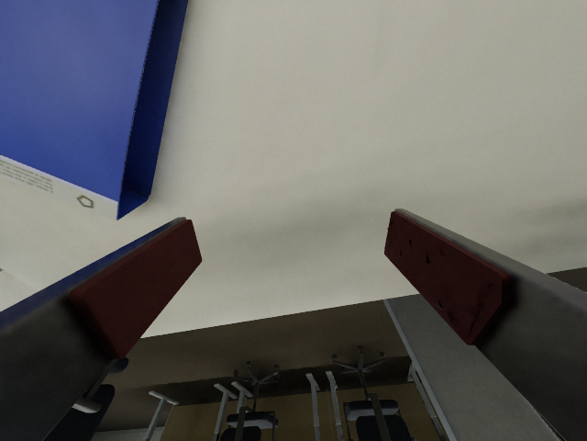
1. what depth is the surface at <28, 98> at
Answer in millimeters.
102
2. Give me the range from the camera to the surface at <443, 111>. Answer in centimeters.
14.0
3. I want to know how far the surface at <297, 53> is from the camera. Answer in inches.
4.7
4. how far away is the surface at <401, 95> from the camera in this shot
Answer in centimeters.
13.4
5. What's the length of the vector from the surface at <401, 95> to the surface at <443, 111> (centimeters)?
3.9
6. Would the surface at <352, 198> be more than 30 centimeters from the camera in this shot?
no
